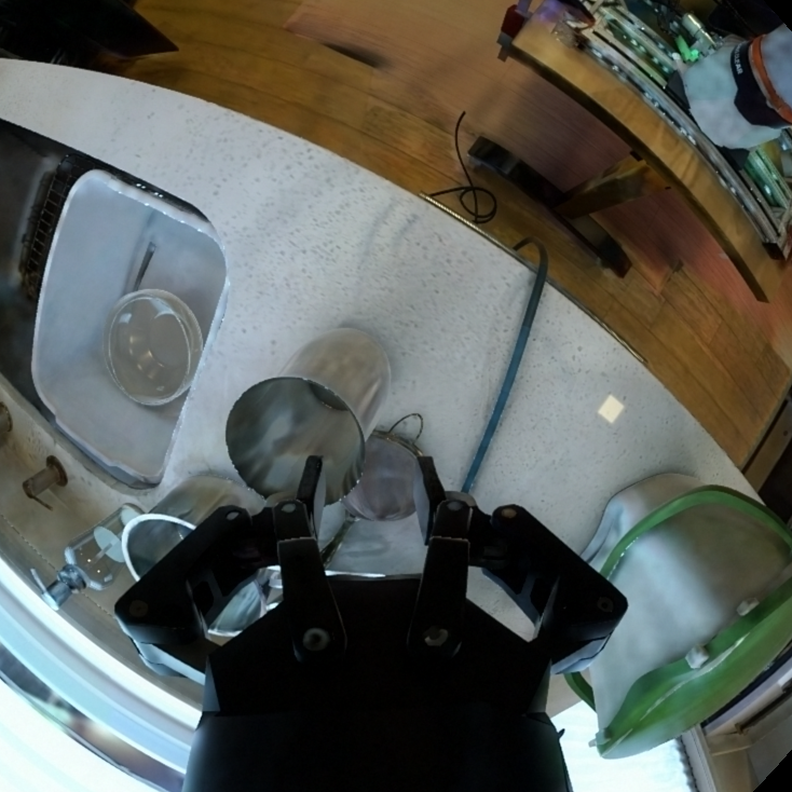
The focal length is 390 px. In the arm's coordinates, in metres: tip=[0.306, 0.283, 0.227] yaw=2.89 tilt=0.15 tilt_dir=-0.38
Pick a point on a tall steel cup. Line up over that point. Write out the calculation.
Tall steel cup: pixel (339, 380)
Going straight down, the gripper lands at: (395, 368)
Error right in the picture ≈ -0.025 m
Error up in the picture ≈ 0.026 m, ignoring height (the point only appears below the landing spot because of the viewpoint)
Picture right, in the arm's axes = (cos(yaw), sin(yaw)) = (cos(2.89), sin(2.89)) = (-0.969, 0.249)
Picture up, in the arm's axes = (-sin(yaw), cos(yaw)) = (-0.249, -0.969)
Move = error right · picture right + error up · picture up = -0.025 · (-0.969, 0.249) + 0.026 · (-0.249, -0.969) = (0.018, -0.031) m
Goal = tip + move = (0.306, 0.283) + (0.018, -0.031) = (0.324, 0.252) m
Length of the move = √(0.018² + (-0.031)²) = 0.036 m
Lined up to begin with (within 0.02 m)? 0.036 ≥ 0.02, so no
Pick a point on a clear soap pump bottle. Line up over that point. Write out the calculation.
Clear soap pump bottle: pixel (87, 568)
Going straight down, the gripper lands at: (395, 368)
Error right in the picture ≈ -0.333 m
Error up in the picture ≈ -0.212 m
Picture right, in the arm's axes = (cos(yaw), sin(yaw)) = (cos(2.89), sin(2.89)) = (-0.969, 0.249)
Picture up, in the arm's axes = (-sin(yaw), cos(yaw)) = (-0.249, -0.969)
Move = error right · picture right + error up · picture up = -0.333 · (-0.969, 0.249) + (-0.212) · (-0.249, -0.969) = (0.375, 0.123) m
Goal = tip + move = (0.306, 0.283) + (0.375, 0.123) = (0.681, 0.406) m
Length of the move = √(0.375² + 0.123²) = 0.395 m
Lined up to begin with (within 0.02 m)? 0.395 ≥ 0.02, so no
